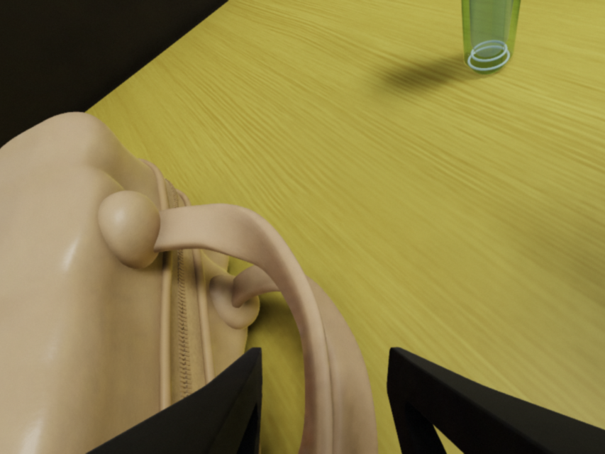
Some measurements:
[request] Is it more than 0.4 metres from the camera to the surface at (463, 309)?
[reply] No
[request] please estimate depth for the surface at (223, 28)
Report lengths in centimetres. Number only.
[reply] 50.5
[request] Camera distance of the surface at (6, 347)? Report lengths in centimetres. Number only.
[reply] 9.4
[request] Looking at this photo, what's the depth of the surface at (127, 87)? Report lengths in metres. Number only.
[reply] 0.520
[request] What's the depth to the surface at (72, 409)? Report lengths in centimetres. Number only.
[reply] 9.0
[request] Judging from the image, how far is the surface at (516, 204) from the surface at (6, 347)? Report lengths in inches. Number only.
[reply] 9.7
